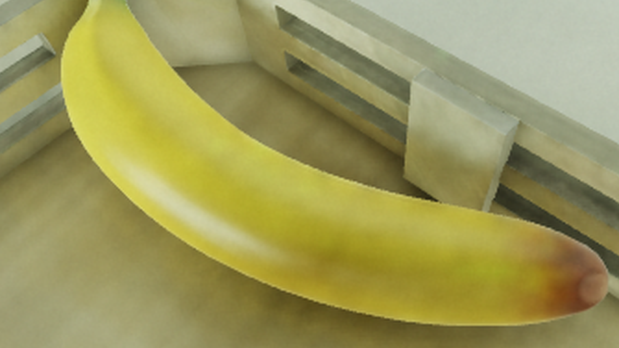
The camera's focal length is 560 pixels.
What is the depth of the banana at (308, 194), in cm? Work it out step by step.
True span ≈ 15.1 cm
Opposite edges: (68, 39), (511, 325)
Span in the image = sqrt((511 - 68)^2 + (325 - 39)^2) = 527 px
Distance = focal length * true span / span in the image = 560 * 15.1 / 527 = 16.0 cm
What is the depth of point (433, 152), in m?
0.17
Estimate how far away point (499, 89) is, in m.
0.15
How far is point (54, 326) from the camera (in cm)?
17.2
